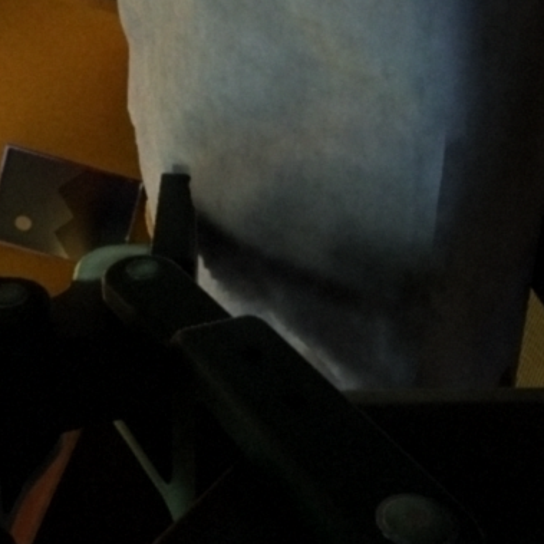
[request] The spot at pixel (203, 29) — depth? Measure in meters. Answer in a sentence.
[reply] The range from the camera to the spot at pixel (203, 29) is 0.12 m.
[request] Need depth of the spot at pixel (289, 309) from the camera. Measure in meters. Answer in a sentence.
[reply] In camera coordinates, the spot at pixel (289, 309) has a depth of 0.13 m.
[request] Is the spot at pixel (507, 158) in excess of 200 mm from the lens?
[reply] no
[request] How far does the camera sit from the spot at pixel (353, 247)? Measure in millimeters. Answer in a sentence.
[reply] Seen from the camera, the spot at pixel (353, 247) lies at a depth of 111 mm.
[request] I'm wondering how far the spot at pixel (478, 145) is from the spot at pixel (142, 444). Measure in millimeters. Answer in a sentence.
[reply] The distance separating the spot at pixel (142, 444) and the spot at pixel (478, 145) is roughly 62 mm.
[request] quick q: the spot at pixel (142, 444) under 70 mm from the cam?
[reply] no
